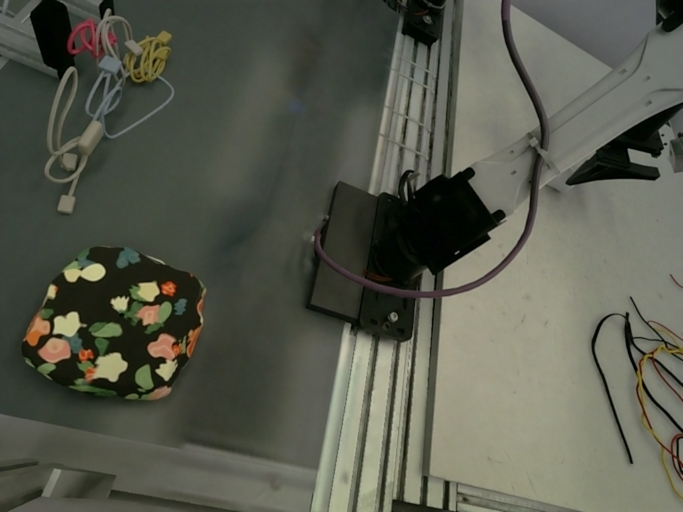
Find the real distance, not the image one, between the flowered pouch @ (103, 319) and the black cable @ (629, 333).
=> 75.8 centimetres
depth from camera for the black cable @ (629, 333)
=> 65.9 centimetres
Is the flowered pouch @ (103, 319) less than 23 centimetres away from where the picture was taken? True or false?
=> false
